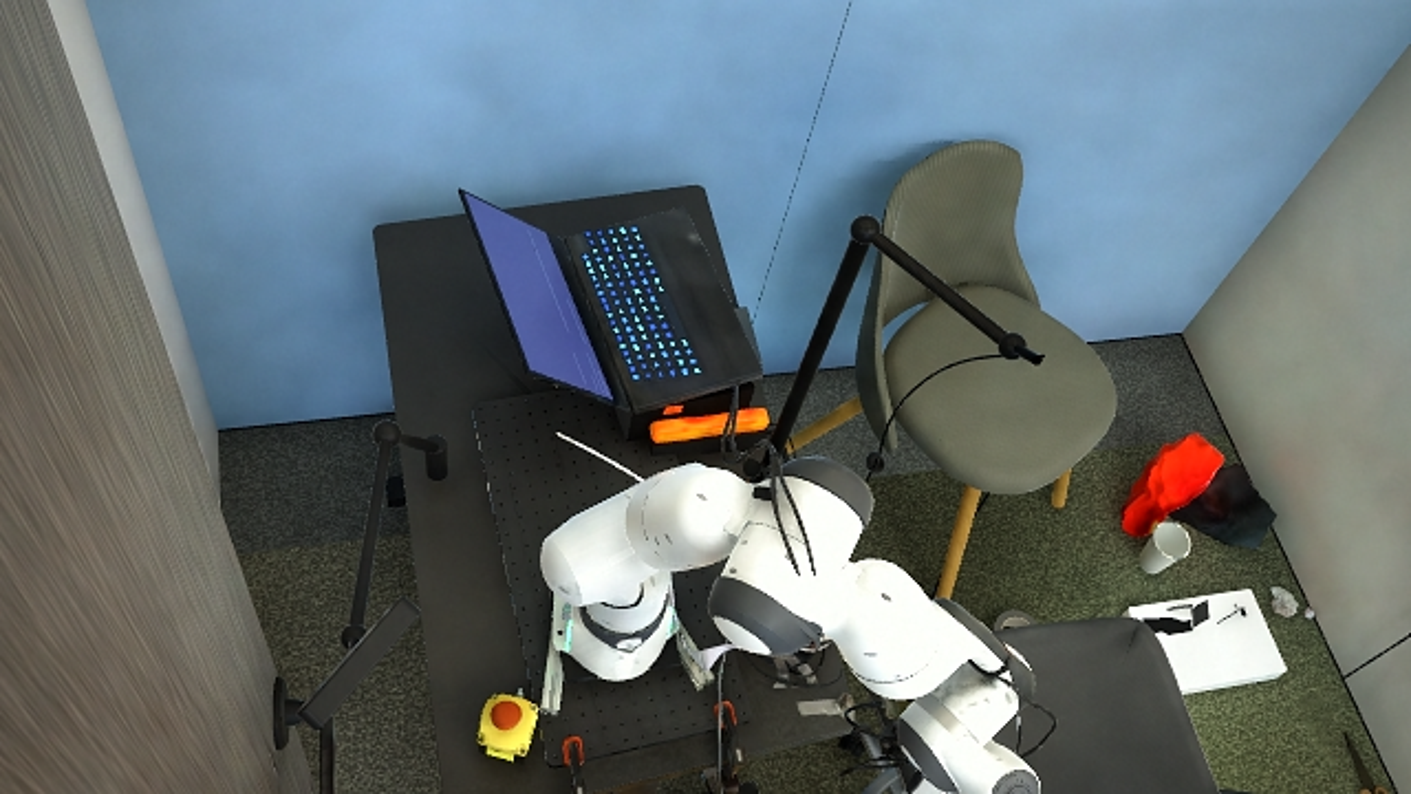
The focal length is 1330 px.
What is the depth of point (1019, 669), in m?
1.583
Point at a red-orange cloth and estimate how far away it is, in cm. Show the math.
Pixel: (1180, 475)
Opposite edges: (1122, 529), (1207, 443)
Size in pixels = sqrt((1207 - 1122)^2 + (529 - 443)^2) = 121 px
Physical size ≈ 27.6 cm
Distance from the camera = focal length * physical size / size in pixels = 1330 * 27.6 / 121 = 303.4 cm
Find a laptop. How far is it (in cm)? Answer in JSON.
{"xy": [706, 351], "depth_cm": 211.4}
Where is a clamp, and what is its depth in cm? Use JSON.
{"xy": [733, 786], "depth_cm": 193.0}
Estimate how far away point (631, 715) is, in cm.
191.3
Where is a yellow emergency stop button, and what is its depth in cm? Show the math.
Pixel: (508, 720)
Opposite edges: (480, 715), (535, 730)
Size in pixels = sqrt((535 - 480)^2 + (730 - 715)^2) = 57 px
Physical size ≈ 7.8 cm
Distance from the camera = focal length * physical size / size in pixels = 1330 * 7.8 / 57 = 182.0 cm
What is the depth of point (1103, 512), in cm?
312.3
